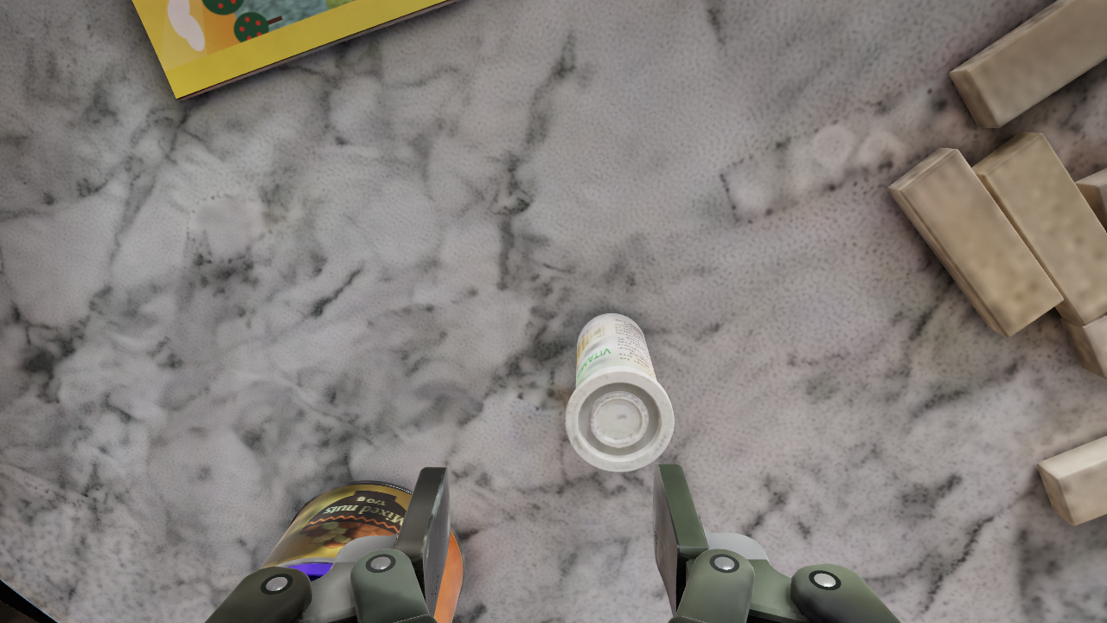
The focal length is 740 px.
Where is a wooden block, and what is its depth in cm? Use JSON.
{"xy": [955, 238], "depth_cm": 28.2}
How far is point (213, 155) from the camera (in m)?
0.30
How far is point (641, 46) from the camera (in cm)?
28.4
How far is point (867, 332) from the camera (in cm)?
30.9
